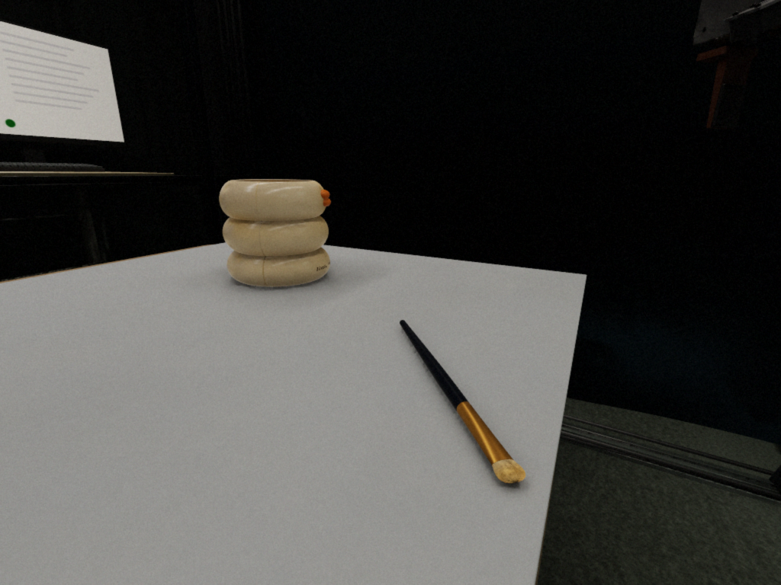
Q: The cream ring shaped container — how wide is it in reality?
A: 0.099 m
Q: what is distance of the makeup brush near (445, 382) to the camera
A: 0.192 m
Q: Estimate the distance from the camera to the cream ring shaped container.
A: 0.352 m
